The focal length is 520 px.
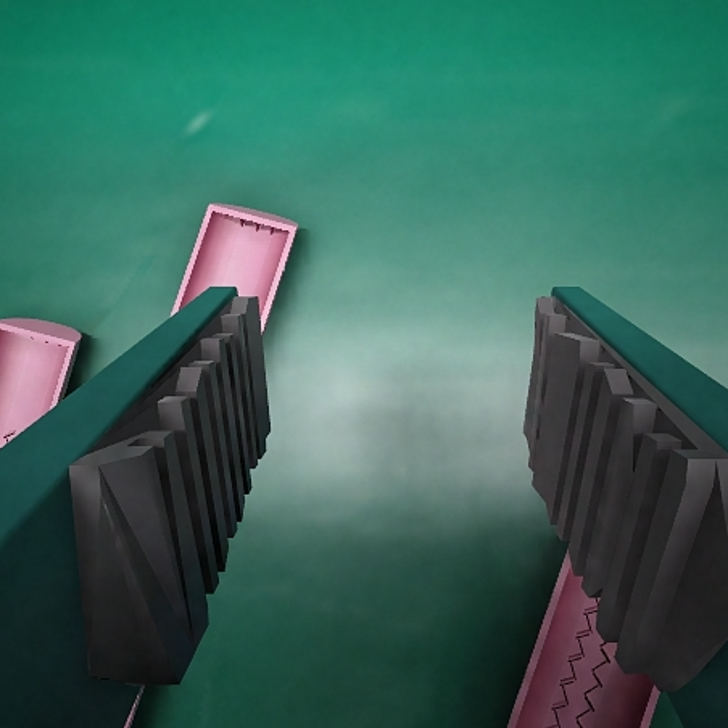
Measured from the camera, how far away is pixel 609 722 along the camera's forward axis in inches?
4.95

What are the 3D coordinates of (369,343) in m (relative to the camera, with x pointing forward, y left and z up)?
(0.154, -0.002, 0.006)

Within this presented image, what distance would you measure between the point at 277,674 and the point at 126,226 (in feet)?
0.48

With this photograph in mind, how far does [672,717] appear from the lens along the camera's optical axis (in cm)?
12.7

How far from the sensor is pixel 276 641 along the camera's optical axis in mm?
148

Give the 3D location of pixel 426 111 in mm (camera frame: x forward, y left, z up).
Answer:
(160, -19, 79)

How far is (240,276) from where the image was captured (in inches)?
6.35

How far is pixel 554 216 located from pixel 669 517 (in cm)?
12.7

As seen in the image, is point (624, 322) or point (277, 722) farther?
point (277, 722)

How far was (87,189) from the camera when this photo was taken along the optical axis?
0.18m

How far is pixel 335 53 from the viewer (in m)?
0.17

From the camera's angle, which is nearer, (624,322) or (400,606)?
(624,322)

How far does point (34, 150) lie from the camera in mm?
186

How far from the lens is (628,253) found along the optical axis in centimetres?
14.3

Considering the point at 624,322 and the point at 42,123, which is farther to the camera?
the point at 42,123

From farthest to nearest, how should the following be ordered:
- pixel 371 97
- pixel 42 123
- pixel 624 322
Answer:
pixel 42 123 > pixel 371 97 > pixel 624 322

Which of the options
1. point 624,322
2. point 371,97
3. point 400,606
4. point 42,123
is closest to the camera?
point 624,322

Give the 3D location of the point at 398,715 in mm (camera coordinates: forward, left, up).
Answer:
(140, -9, -95)

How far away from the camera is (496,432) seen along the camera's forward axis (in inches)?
5.67

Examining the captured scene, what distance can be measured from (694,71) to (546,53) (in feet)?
0.14

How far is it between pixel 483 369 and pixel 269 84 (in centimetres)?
11.7

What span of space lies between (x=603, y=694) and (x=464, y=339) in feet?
0.32

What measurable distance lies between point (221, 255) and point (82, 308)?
2.08 inches
